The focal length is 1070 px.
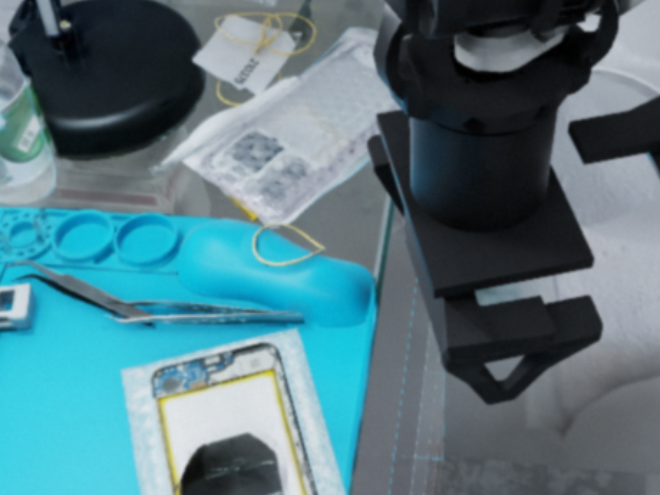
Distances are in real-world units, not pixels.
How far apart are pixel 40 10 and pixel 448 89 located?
0.43m

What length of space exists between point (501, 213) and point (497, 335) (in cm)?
4.8

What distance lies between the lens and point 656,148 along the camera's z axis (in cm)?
43.7

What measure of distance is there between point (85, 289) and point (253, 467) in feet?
0.57

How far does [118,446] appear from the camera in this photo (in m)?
0.61

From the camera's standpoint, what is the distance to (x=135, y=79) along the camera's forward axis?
776 millimetres

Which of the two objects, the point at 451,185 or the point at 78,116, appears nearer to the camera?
the point at 451,185

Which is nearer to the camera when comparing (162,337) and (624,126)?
(624,126)

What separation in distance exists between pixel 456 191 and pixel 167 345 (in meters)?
0.30

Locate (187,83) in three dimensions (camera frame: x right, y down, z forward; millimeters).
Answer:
(-103, -118, 779)

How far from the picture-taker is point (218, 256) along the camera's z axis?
0.68 meters

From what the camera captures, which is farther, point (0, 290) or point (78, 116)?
point (78, 116)

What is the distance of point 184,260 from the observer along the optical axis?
0.69 meters

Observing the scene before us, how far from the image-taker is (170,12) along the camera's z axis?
0.83 m

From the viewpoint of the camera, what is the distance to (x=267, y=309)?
2.188ft

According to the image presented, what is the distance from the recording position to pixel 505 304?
431mm

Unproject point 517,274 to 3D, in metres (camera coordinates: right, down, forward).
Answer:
(0.073, 0.011, 0.413)
